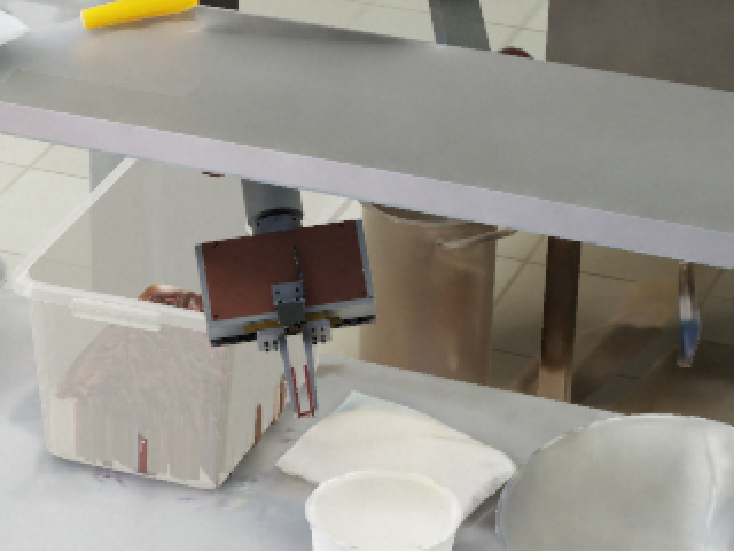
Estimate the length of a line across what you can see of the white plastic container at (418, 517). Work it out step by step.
Physical size ≈ 12.2 cm
Edges: (314, 548), (451, 548)
Size in the image = 451 - 314 = 137 px
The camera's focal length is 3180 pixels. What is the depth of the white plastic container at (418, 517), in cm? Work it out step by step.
Distance from the camera = focal length · physical size / size in the image = 3180 · 12.2 / 137 = 283.2 cm
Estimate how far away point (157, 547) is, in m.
2.980
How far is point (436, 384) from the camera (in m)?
3.227
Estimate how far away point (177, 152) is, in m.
2.672
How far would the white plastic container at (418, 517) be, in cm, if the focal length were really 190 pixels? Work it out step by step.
Distance from the camera = focal length · physical size / size in the image = 190 · 12.2 / 137 = 16.9 cm
